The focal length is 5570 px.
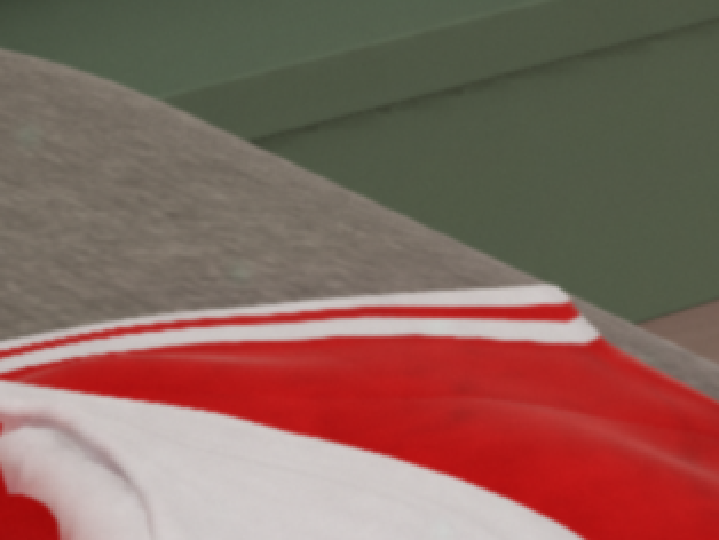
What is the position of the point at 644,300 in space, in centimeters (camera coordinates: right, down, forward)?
(8.9, 1.0, 174.4)

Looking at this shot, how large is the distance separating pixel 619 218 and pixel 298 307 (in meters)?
0.933

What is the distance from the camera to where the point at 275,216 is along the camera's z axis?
2.997 feet

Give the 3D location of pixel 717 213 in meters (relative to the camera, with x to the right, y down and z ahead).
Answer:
(0.113, -0.018, 1.751)

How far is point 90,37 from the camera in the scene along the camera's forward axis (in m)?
1.628

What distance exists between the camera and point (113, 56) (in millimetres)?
1615

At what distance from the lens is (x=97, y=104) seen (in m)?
0.976

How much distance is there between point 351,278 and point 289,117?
74.3 centimetres

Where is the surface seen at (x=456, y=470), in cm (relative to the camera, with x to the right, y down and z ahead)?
(1.3, 2.6, 72.1)

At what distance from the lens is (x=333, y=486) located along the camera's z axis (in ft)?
2.115

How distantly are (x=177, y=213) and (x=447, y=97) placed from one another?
0.764 m

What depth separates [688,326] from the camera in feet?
5.731

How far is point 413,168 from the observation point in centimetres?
166.2

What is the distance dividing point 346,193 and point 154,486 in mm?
326

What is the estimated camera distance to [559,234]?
1710 millimetres

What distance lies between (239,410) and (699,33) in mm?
997

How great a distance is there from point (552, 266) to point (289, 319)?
92.7cm

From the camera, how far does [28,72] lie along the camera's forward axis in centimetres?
99.1
